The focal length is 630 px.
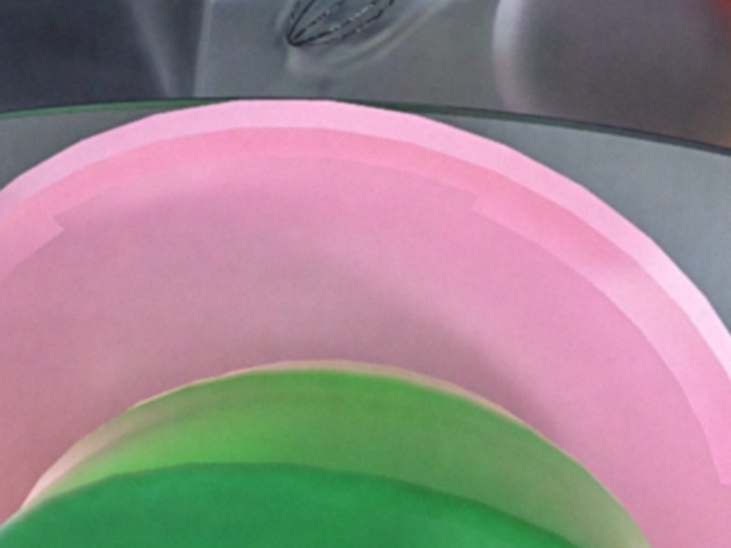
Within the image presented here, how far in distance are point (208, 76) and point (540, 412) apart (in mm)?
364

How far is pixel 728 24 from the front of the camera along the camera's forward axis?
38.9 centimetres

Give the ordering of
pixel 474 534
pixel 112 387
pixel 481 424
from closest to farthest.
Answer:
pixel 474 534 → pixel 481 424 → pixel 112 387

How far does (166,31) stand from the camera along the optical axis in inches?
13.56

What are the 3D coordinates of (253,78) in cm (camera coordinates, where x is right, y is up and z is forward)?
(-7.6, 13.3, 41.1)

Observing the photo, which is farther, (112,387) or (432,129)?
(112,387)

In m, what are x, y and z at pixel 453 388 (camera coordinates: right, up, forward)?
(0.015, -0.019, 0.104)

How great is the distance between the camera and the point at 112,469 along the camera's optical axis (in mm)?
63

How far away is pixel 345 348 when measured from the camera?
0.120 m

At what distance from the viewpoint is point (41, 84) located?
22.9cm

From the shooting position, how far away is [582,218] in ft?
0.287

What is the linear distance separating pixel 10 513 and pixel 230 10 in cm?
37.1

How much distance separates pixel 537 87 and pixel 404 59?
0.090 meters

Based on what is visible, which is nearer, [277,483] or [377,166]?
[277,483]

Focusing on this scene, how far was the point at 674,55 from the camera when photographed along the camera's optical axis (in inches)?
15.53

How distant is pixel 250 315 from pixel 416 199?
0.040m

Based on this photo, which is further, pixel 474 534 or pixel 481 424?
pixel 481 424

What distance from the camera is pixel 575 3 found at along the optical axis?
0.396 metres

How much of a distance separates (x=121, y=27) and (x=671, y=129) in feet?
1.146

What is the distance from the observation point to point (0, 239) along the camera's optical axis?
96 mm

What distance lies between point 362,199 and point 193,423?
0.044 meters

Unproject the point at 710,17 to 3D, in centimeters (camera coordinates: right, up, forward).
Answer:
(24.3, 19.6, 39.0)

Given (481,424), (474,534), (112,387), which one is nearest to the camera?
(474,534)
